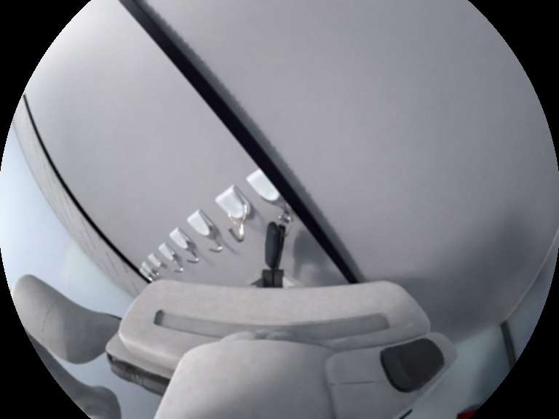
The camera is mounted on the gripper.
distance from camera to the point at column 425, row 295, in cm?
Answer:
The camera is 23.2 centimetres from the point at column 425, row 295.
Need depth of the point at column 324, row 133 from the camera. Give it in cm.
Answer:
Roughly 13.6 centimetres from the viewpoint.
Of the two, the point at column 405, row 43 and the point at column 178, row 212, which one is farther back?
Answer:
the point at column 178, row 212
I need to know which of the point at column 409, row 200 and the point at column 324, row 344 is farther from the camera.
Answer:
Farther: the point at column 409, row 200
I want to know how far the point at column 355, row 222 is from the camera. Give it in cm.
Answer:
17.8 centimetres, roughly.
